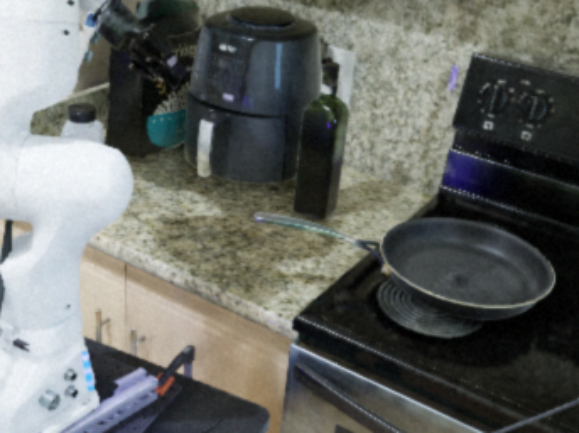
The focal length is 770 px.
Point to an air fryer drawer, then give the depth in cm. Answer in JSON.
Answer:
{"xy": [259, 152], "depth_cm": 158.7}

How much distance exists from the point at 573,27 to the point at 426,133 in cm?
36.6

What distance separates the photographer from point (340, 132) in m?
1.461

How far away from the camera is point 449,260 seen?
1303 mm

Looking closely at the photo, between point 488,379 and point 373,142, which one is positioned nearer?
point 488,379

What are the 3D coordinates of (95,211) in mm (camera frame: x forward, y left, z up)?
(925, 235, 6)

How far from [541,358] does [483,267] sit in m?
0.220

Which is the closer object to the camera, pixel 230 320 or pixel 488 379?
pixel 488 379

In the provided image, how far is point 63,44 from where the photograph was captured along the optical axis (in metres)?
0.890

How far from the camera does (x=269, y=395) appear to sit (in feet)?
4.434

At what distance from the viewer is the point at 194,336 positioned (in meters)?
1.402

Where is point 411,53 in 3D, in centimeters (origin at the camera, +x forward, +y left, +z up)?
(159.6, -25.2, 34.0)

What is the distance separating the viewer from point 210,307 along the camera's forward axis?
1.352 m

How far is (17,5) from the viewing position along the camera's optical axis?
2.801 feet

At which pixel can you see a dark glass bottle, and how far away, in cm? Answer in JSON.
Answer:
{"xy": [324, 172], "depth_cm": 147.8}

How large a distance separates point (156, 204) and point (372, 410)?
0.644 meters

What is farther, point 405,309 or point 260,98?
point 260,98

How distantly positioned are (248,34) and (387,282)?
0.587m

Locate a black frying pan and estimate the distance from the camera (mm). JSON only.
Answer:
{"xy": [463, 263], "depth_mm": 1297}

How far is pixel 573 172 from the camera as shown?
1.436 m
